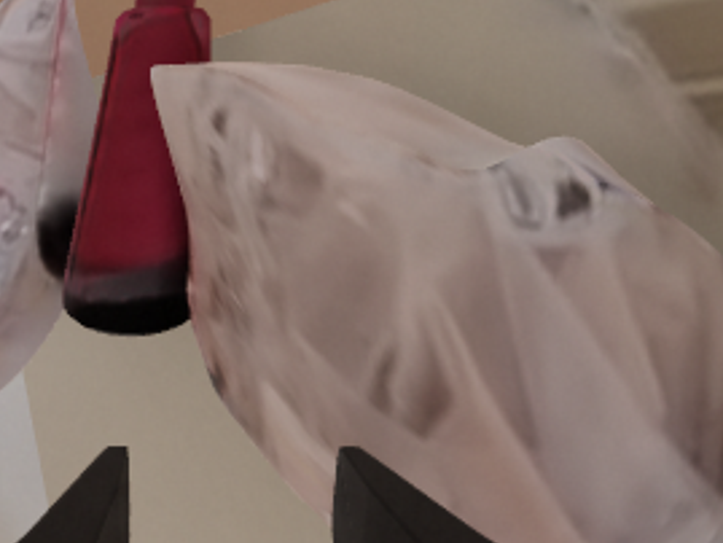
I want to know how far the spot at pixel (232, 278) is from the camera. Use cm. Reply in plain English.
Depth: 18.8 cm.
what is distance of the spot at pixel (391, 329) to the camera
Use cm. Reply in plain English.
Close to 15.1 cm.
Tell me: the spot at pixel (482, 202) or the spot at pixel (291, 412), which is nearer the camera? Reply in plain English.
The closer one is the spot at pixel (482, 202).
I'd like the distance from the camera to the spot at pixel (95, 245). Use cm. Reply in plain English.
Maybe 22.2 cm.
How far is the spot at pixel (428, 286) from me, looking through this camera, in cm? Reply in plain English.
Its depth is about 14.8 cm.
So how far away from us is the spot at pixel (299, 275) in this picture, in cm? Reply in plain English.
Maybe 16.3 cm.
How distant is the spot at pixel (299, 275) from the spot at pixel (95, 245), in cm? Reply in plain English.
8.6 cm
